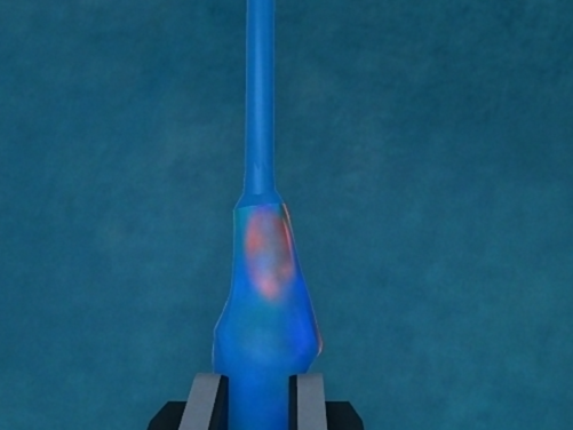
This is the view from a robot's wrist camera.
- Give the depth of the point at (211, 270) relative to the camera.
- That's 19 cm.
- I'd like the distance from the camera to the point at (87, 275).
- Depth: 19 cm.
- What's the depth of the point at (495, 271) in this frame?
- 18 cm from the camera.
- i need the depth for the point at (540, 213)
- Close to 18 cm.
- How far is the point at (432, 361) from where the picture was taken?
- The point at (432, 361) sits about 18 cm away.
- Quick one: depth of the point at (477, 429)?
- I'd estimate 18 cm.
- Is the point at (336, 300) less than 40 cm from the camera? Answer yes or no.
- Yes.
